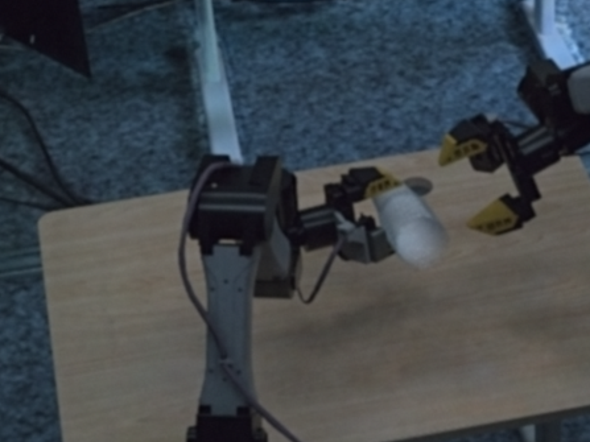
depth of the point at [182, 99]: 13.6 feet
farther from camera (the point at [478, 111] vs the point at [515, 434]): the point at [478, 111]
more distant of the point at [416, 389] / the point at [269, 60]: the point at [269, 60]
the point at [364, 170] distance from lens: 8.3 feet
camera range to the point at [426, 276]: 8.7 feet
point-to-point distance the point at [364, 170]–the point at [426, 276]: 0.7 feet
